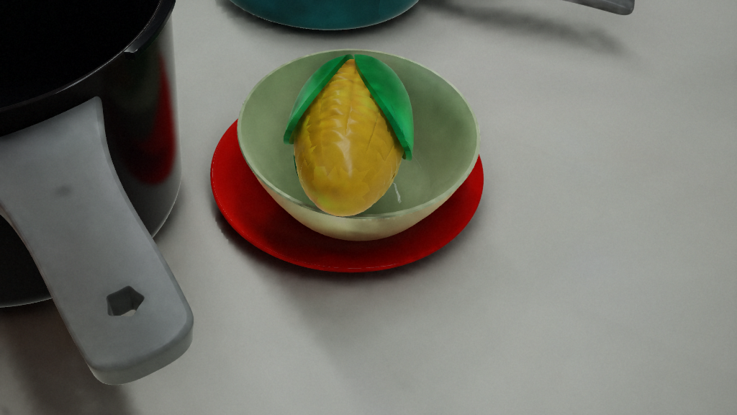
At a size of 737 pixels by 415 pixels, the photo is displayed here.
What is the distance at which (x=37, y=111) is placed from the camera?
0.18 meters

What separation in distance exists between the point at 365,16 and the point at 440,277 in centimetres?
14.7

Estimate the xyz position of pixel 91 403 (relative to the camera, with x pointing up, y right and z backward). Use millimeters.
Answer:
(-56, -79, -217)

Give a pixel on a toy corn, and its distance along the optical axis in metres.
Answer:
[340, 102], 0.228 metres

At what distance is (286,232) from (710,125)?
0.20 meters

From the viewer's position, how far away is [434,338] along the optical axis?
242 millimetres

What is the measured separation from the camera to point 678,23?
0.39 metres

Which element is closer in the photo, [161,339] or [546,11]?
[161,339]

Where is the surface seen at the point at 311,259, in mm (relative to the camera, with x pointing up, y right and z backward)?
(-17, -19, -249)

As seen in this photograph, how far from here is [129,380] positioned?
0.15m

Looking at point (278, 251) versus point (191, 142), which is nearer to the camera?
point (278, 251)

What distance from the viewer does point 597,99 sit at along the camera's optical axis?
1.111ft

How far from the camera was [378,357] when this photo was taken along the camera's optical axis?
0.23m

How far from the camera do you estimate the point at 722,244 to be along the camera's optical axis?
281 mm

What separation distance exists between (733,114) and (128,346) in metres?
0.29

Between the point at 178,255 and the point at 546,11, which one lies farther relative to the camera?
the point at 546,11

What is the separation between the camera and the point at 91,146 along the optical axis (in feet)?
0.60

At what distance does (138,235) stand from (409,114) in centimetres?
10.2
